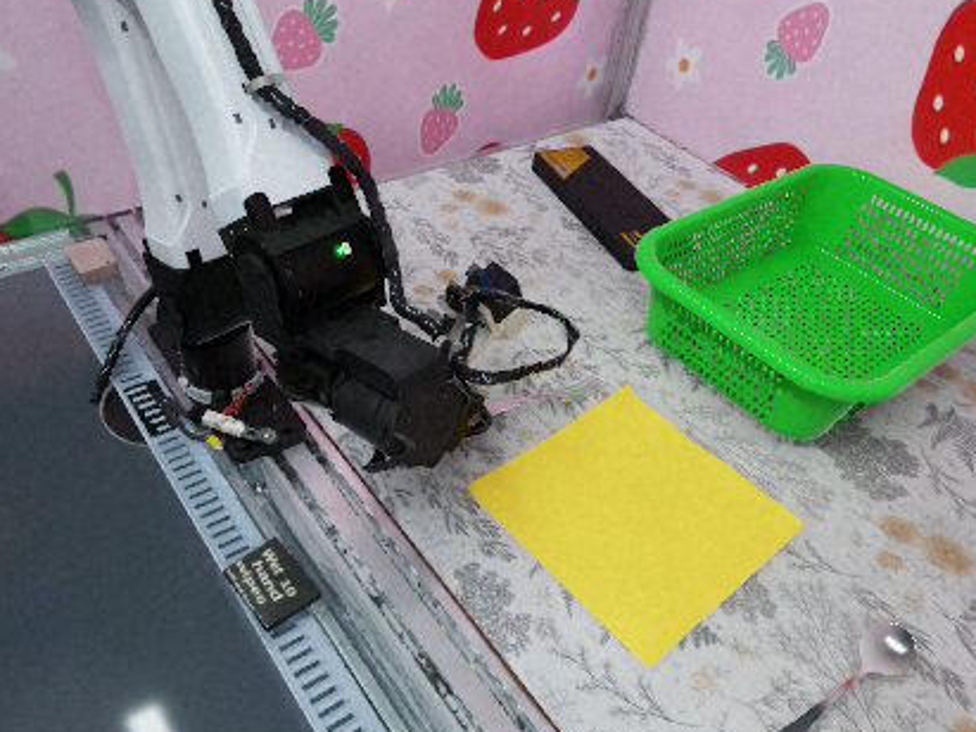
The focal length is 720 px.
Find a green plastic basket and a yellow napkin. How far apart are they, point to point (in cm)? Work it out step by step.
Green plastic basket: at (794, 393), depth ≈ 61.6 cm
Yellow napkin: at (601, 516), depth ≈ 59.3 cm
Offset in the image plane ≈ 19.8 cm
Depth offset = 61.6 - 59.3 = 2.3 cm
Distance = sqrt(offset in the image plane^2 + depth offset^2) = sqrt(19.8^2 + 2.3^2) = 19.9 cm
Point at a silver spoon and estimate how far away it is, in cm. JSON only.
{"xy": [896, 642], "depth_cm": 53.0}
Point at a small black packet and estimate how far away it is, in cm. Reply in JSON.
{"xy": [262, 588], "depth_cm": 50.8}
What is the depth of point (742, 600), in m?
0.553
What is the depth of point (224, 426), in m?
0.591
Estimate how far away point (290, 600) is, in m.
0.504
